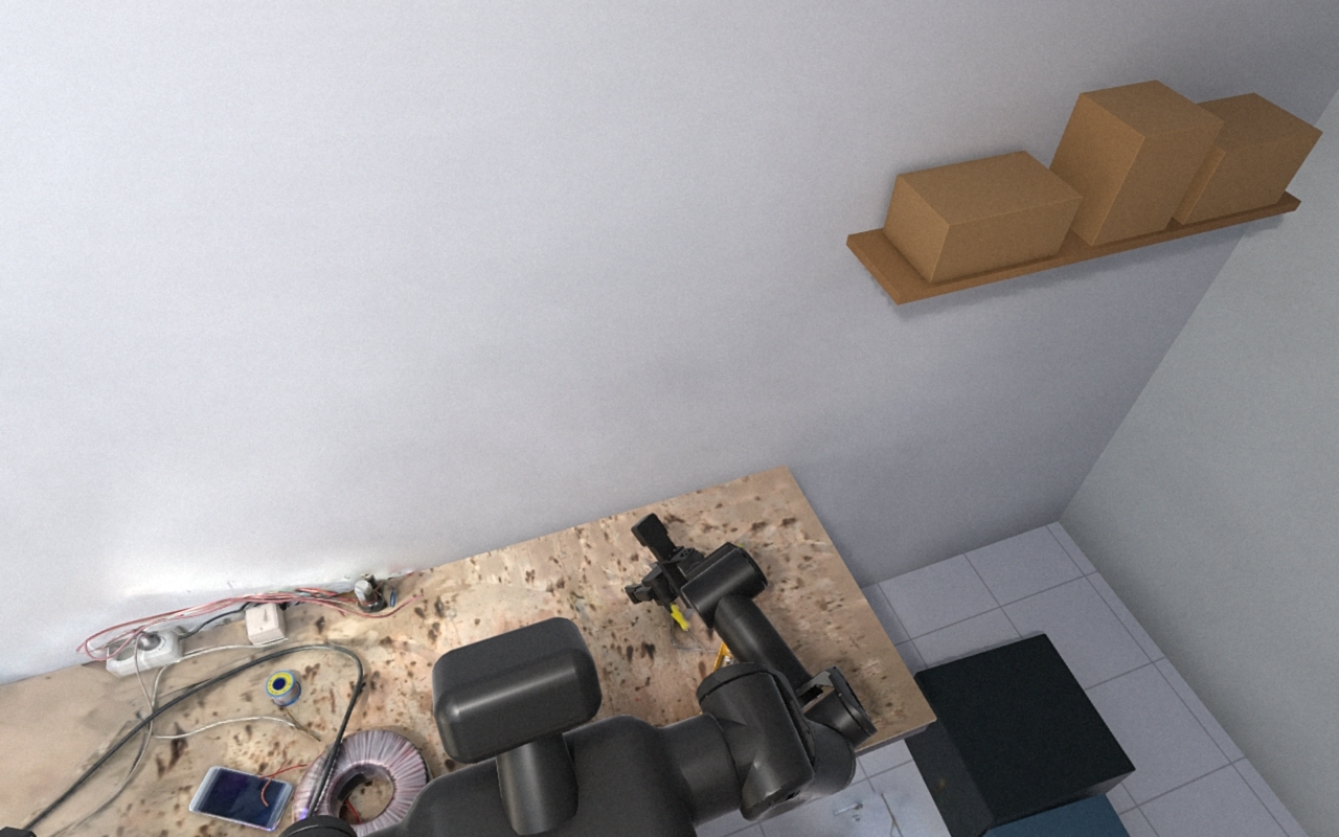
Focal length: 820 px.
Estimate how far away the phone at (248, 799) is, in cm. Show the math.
Actual size ≈ 15.3 cm
Opposite edges: (199, 787), (286, 808)
Size in pixels = √((286 - 199)² + (808 - 787)²) = 89 px
Depth = focal length × actual size / size in pixels = 820 × 15.3 / 89 = 141.0 cm
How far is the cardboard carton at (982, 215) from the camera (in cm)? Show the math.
Actual size ≈ 18.5 cm
Opposite edges: (972, 160), (992, 268)
Size in pixels = √((992 - 972)² + (268 - 160)²) = 110 px
Depth = focal length × actual size / size in pixels = 820 × 18.5 / 110 = 137.9 cm
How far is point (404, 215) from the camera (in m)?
1.08
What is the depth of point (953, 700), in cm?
198.6
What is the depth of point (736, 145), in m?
1.19
